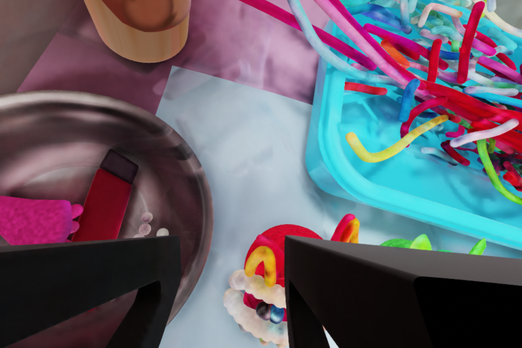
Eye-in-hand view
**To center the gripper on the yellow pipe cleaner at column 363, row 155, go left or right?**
right

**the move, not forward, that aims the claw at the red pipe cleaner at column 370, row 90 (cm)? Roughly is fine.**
right 12, up 8

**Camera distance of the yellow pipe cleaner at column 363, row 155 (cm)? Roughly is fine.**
17

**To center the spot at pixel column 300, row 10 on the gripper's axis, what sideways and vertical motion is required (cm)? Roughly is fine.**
right 3, up 12

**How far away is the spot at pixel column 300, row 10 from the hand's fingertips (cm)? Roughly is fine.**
16

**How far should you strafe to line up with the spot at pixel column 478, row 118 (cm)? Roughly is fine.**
right 18

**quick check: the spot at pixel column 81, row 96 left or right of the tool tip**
left

